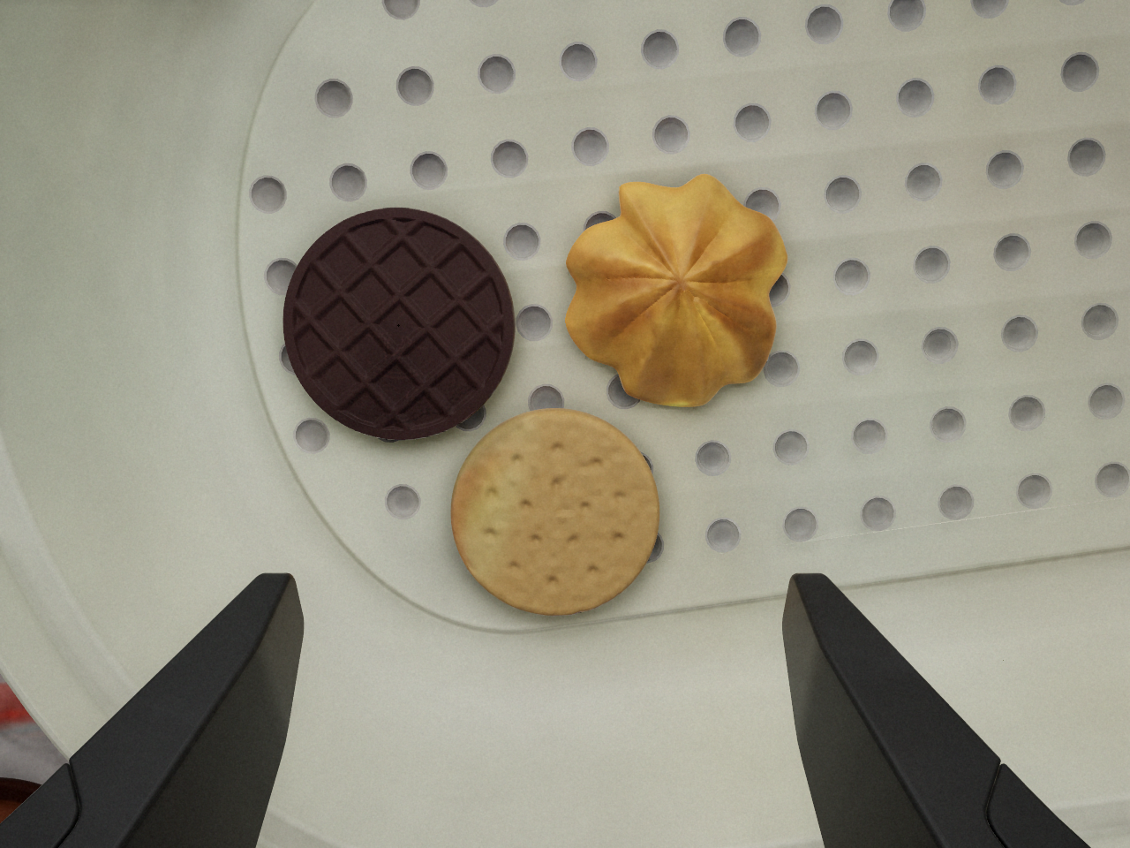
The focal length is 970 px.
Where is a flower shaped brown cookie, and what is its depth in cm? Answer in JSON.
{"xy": [681, 271], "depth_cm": 17.7}
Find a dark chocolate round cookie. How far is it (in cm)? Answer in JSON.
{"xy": [407, 361], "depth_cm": 18.8}
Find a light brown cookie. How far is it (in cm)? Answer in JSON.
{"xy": [553, 476], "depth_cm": 18.9}
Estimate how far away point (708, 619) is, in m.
0.202
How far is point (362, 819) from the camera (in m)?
0.174
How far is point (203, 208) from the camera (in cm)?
19.2
